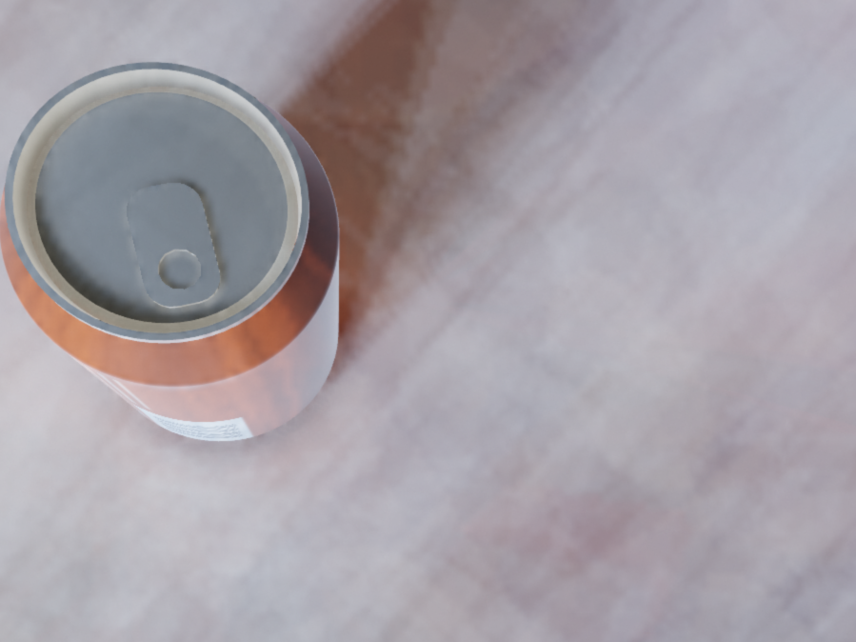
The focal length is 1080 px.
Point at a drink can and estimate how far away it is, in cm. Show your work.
Location: (232, 210)
Edges: (84, 367), (285, 119)
Apparent span = sqrt((285 - 84)^2 + (367 - 119)^2) = 319 px
True span ≈ 6.3 cm
Distance = focal length * true span / apparent span = 1080 * 6.3 / 319 = 21.3 cm
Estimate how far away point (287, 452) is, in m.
0.322
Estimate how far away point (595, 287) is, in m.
0.349
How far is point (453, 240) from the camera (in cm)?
34.1
